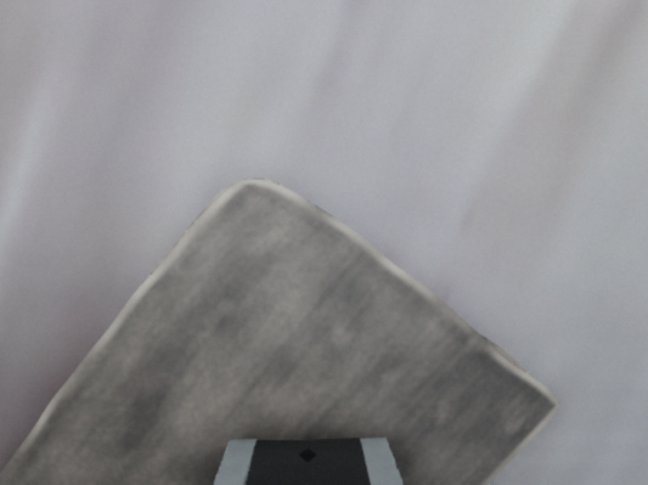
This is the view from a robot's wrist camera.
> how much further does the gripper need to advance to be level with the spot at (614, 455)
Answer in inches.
Approximately 0.2 in.
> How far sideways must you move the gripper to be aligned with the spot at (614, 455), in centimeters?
Estimate: 6.1 cm right.
